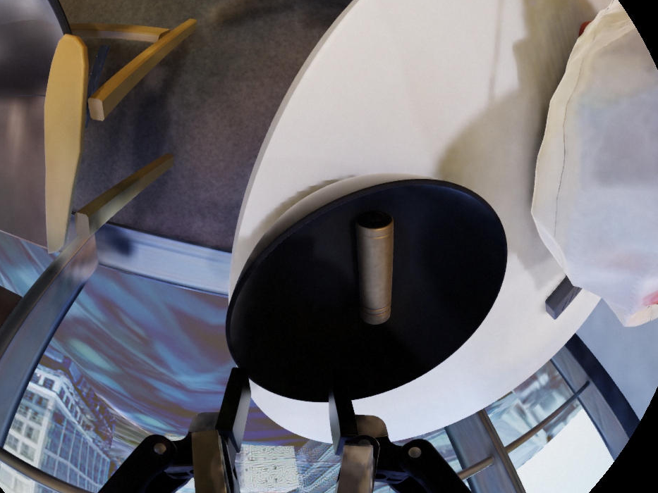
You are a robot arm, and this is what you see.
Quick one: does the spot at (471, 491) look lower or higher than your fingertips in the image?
lower
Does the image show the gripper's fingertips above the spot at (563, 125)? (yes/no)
no
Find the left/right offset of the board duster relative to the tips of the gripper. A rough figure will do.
right: 0.42 meters
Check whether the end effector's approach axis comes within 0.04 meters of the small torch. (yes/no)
no
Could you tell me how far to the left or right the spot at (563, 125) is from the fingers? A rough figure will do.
right: 0.18 meters
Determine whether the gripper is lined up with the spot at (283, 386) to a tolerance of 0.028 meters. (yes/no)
no
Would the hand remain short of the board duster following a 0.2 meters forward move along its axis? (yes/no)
no
